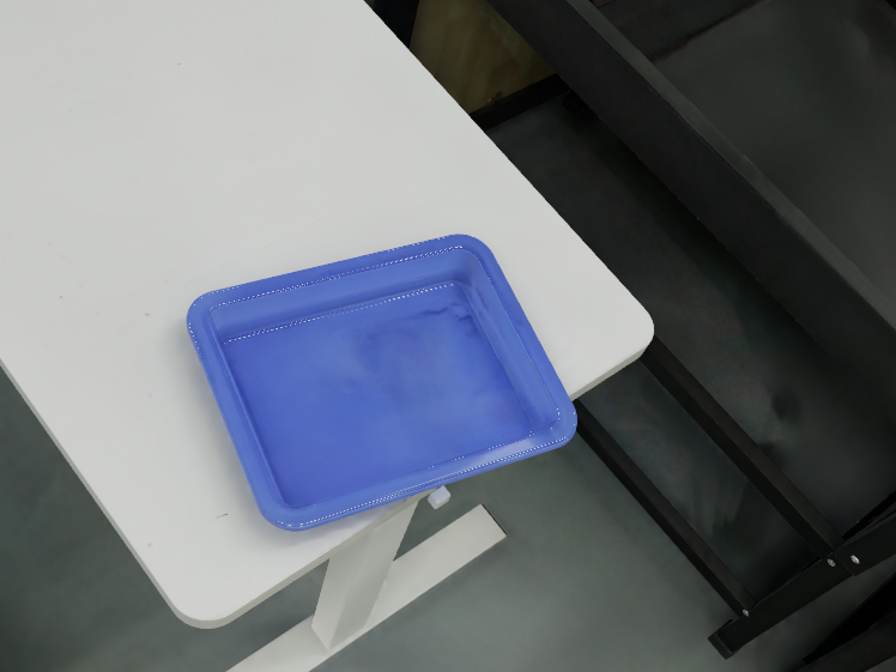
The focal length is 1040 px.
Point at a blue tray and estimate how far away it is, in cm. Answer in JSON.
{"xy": [407, 382], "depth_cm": 104.1}
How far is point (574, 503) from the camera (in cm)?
189.0
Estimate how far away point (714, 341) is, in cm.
211.8
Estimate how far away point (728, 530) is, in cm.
193.2
